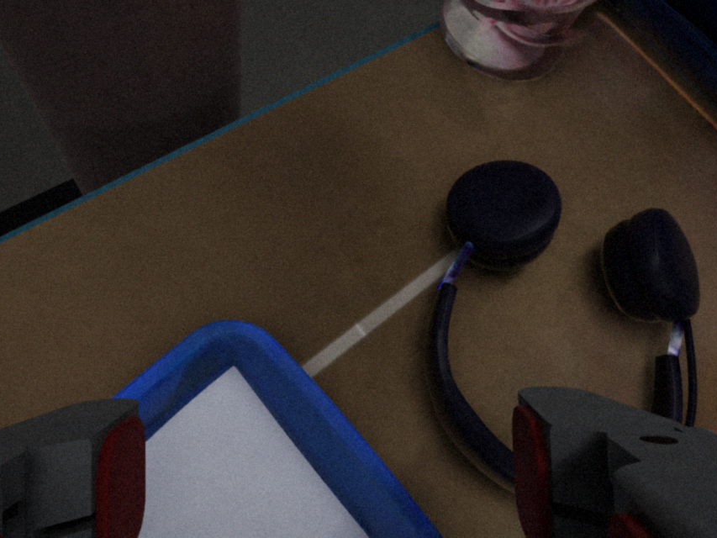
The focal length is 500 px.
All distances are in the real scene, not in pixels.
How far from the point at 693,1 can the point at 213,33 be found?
372mm

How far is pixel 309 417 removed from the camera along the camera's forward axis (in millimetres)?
229

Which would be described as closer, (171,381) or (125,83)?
(171,381)

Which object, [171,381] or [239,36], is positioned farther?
[239,36]

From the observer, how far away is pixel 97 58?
0.881 feet

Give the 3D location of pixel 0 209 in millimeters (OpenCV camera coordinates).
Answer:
(-734, -121, 1003)

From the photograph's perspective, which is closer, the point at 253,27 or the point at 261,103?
the point at 261,103

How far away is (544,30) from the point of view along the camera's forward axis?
37.7 cm

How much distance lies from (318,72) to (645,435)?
1363 millimetres

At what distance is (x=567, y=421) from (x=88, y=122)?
0.332 metres

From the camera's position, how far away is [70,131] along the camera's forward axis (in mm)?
336

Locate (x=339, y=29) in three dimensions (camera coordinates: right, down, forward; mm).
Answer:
(-55, -677, 1399)

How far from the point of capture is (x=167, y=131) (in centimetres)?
34.0

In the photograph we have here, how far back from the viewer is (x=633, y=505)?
0.066 m

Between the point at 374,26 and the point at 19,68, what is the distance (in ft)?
4.267

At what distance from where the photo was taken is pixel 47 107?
1.053 feet

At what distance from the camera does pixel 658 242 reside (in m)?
0.280
